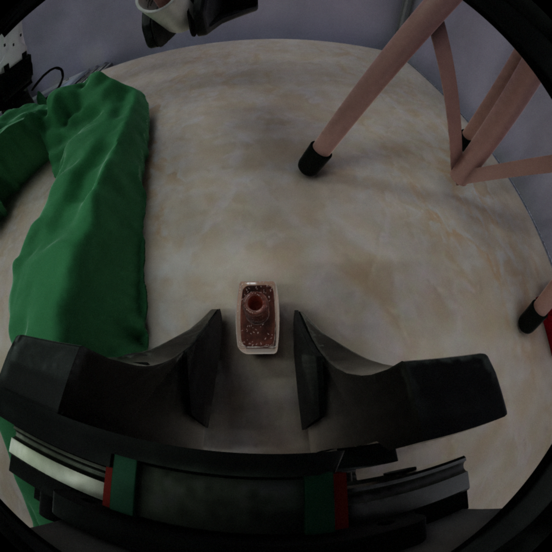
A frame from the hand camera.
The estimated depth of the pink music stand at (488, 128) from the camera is 11.7 cm.
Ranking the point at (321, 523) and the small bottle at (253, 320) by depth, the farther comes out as the small bottle at (253, 320).
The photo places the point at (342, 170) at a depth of 20.8 cm.
